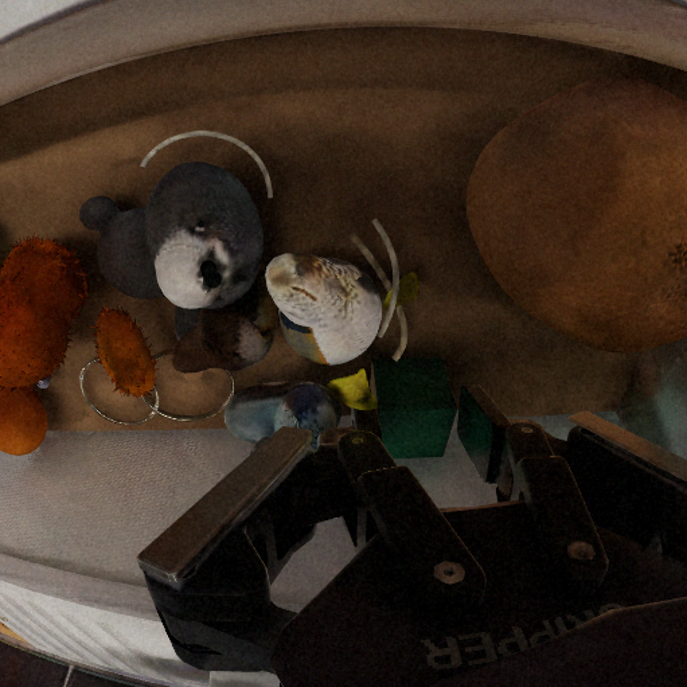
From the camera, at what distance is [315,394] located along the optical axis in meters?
0.144

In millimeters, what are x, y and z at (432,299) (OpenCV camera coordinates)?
(32, -16, 158)

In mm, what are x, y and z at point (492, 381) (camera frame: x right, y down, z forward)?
(64, 16, 184)

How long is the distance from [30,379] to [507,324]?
166 millimetres

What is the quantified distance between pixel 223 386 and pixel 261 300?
6.7 cm

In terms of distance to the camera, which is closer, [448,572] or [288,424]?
[448,572]

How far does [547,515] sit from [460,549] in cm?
2.1

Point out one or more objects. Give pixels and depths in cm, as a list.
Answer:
- orange brown plush toy (38, 277): 10.8 cm
- metallic rings (190, 418): 18.8 cm
- grey plush toy (170, 252): 10.0 cm

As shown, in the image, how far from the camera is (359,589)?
0.070m

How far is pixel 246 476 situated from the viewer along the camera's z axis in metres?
0.095

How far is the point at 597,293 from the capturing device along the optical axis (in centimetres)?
8.0

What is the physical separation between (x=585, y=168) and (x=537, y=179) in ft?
0.034

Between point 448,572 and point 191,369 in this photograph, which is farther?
point 191,369

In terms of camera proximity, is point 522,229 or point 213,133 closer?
point 522,229

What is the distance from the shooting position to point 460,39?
10.3 centimetres

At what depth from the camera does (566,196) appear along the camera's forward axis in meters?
0.075

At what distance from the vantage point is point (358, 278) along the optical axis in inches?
4.62

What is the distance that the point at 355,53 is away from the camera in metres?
0.107
